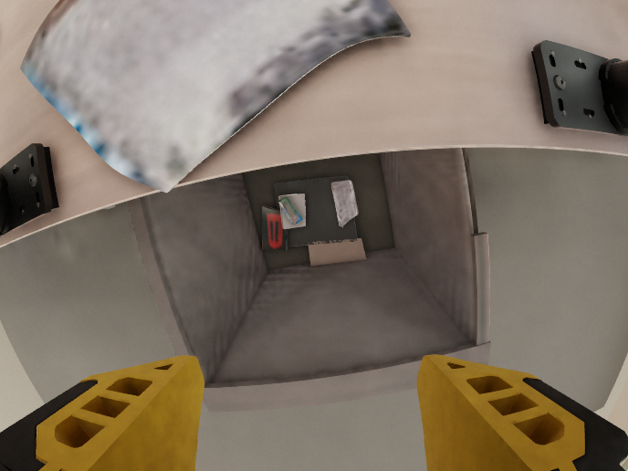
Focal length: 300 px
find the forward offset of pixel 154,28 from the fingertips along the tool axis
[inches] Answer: 5.0
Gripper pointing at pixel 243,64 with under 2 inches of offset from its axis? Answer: No
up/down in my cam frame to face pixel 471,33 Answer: up
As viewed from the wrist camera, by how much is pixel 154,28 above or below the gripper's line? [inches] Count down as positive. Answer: -6.0
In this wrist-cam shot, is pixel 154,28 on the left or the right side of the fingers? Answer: left
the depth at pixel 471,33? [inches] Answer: 6.0
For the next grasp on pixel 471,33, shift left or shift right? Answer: right
